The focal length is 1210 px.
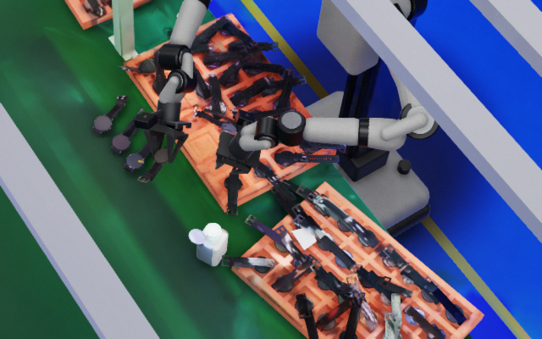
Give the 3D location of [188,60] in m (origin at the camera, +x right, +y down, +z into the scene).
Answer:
(-0.195, -0.257, 2.861)

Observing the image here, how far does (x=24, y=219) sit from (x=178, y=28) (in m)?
1.243

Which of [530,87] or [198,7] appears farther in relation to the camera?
[530,87]

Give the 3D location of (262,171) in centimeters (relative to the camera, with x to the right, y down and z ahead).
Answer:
(-2.2, 0.5, 297.7)

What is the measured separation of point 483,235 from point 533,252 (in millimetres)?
164

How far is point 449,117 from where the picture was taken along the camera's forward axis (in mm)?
1844

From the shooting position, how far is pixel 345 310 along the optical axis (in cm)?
280.2

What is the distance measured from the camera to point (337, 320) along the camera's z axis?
9.228ft

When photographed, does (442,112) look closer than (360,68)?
Yes

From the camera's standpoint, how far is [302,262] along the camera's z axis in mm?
2860

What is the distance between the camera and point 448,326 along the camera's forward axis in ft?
9.218

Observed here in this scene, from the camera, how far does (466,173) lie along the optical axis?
3.935 m

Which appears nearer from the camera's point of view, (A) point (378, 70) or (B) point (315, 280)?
(B) point (315, 280)

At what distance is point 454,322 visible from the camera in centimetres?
282.5

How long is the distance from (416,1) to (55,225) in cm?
127.0

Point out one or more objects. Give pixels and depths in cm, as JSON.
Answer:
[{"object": "orange tray", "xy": [340, 267], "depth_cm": 287.4}, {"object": "black wristwatch", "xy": [159, 154], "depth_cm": 292.5}]

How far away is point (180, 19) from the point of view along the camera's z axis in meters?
2.901

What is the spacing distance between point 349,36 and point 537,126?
129.7 centimetres
